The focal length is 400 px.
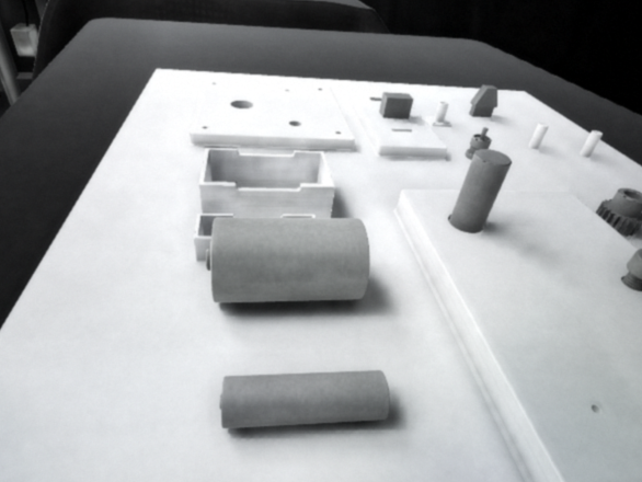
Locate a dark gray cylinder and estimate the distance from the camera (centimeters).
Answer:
(471, 215), 18.8 centimeters

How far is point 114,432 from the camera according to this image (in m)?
0.117

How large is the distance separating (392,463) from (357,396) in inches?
0.86

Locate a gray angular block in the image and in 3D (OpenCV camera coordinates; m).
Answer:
(484,103), at (0.143, -0.120, 0.353)

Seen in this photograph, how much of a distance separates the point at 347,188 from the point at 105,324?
0.146 m

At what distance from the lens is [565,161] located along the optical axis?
0.999 ft

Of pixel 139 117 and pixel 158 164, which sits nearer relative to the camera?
pixel 158 164

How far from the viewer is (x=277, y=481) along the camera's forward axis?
0.366ft

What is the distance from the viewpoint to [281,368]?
0.139 meters

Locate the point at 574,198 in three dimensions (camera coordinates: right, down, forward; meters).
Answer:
(0.144, -0.024, 0.231)

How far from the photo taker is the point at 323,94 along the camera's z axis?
1.119ft

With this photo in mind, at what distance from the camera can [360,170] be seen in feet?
0.851

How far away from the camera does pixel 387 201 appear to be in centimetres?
23.3

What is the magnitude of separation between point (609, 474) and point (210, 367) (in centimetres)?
12.0

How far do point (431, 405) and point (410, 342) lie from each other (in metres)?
0.026

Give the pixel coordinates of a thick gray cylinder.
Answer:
(282, 248)

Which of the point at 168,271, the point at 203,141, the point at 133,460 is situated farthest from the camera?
the point at 203,141

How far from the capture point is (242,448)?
0.385 ft

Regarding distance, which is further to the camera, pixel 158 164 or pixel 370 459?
pixel 158 164

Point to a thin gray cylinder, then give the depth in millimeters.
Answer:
[357,404], 120 millimeters

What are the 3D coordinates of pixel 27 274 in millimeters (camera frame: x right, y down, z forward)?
(-124, 14, 169)
